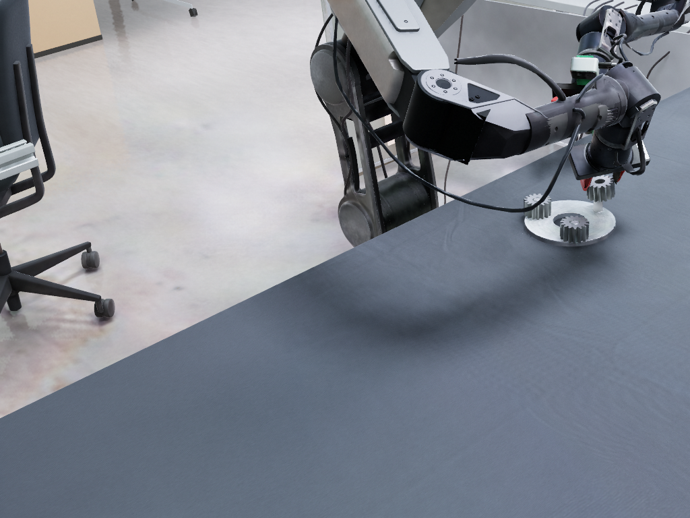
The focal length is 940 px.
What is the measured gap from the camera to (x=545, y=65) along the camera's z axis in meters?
2.841

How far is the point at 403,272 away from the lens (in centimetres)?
137.6

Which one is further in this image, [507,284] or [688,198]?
[688,198]

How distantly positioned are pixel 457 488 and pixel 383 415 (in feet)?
0.484

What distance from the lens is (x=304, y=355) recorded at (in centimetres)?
122.1

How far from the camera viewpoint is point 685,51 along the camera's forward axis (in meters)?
2.437

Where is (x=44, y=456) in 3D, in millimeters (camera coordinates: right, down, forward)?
(-351, 230, 1095)

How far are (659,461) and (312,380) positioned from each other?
41.9 centimetres

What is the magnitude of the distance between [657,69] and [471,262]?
141.8 cm

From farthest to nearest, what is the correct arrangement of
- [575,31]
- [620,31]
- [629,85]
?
[575,31] → [620,31] → [629,85]

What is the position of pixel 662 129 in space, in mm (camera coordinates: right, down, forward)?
(587, -240, 1732)

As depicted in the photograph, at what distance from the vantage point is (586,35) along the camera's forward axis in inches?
63.47

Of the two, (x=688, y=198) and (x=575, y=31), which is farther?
(x=575, y=31)

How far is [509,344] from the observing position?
47.20 inches

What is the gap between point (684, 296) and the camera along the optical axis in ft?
4.117

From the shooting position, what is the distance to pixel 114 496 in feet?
3.362

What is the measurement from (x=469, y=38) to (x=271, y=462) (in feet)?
7.357

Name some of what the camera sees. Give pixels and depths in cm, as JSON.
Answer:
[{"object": "round metal plate", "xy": [600, 225], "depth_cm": 142.6}, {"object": "grey gear", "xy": [604, 189], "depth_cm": 142.6}]
